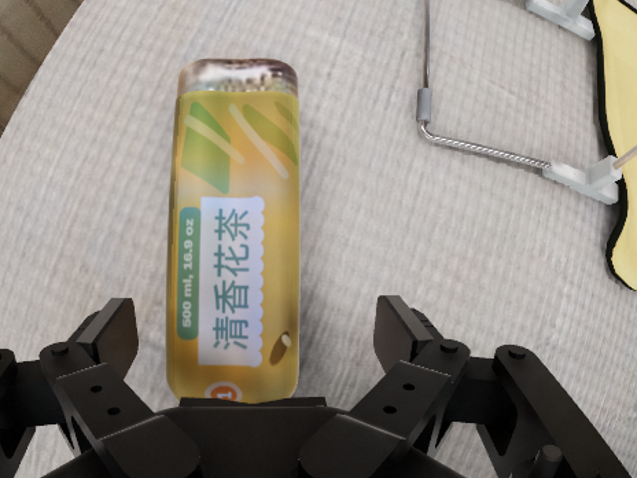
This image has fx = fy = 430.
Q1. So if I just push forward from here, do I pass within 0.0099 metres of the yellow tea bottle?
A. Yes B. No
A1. B

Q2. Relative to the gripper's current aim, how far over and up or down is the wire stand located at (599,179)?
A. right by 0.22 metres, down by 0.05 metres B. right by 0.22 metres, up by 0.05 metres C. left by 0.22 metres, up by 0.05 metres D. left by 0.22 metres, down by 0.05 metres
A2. B

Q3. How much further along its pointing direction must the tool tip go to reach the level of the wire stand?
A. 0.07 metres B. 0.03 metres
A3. A

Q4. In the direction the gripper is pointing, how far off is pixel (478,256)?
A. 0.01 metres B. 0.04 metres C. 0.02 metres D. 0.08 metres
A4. D

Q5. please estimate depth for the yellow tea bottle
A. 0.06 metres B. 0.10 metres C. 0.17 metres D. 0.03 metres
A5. C

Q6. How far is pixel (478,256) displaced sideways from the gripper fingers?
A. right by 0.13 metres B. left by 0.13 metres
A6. A

